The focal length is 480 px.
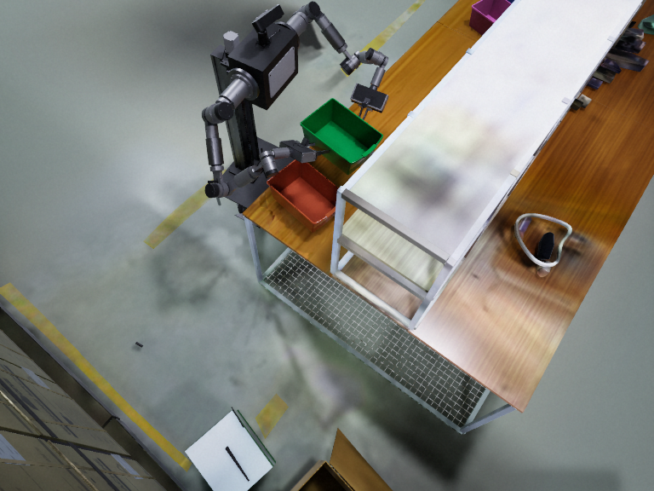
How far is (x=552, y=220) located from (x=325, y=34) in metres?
1.413

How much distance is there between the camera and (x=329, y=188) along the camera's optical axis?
2.272 meters

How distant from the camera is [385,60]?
217.3 centimetres

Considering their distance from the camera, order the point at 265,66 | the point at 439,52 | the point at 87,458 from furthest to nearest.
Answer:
the point at 439,52
the point at 265,66
the point at 87,458

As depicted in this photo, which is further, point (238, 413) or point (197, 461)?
point (238, 413)

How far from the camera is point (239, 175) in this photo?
2.031 m

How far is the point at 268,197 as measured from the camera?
2.341 metres

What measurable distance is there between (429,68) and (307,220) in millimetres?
1319

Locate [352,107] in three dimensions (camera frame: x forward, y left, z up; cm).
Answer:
(263.6, -14.4, 76.3)

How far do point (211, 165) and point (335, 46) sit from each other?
885 millimetres

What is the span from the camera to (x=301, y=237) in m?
2.242

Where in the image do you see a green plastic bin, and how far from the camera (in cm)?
(331, 122), 234.3 cm

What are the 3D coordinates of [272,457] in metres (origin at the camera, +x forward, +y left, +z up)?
(2.539, 0.293, -1.130)

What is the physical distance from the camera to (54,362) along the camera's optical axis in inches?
103.41

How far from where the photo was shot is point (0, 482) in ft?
3.557

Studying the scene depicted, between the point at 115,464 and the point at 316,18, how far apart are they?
7.228 ft

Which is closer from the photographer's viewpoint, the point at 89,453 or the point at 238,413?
the point at 89,453

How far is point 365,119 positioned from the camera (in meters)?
2.599

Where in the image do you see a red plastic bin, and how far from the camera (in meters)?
(292,188), 2.368 meters
